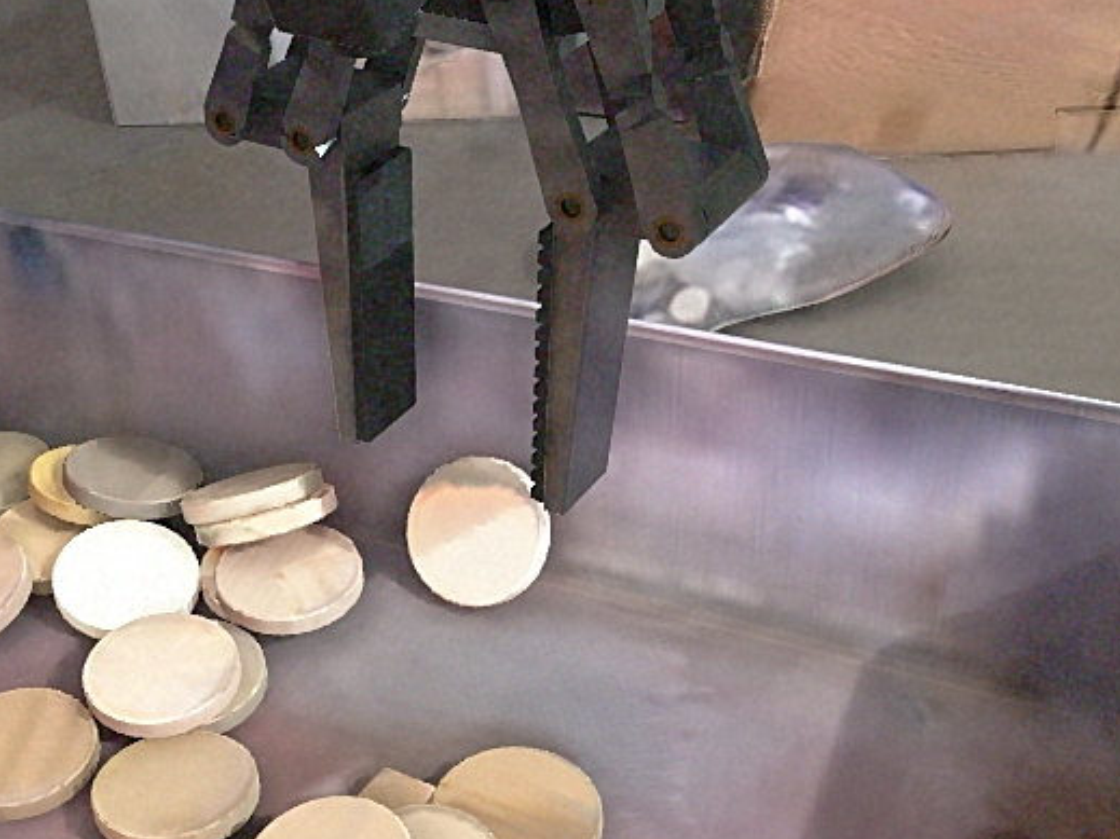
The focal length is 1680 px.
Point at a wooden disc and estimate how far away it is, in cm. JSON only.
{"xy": [471, 503], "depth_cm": 38.9}
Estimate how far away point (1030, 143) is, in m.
2.07
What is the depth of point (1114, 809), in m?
0.33
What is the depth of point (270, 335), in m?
0.40
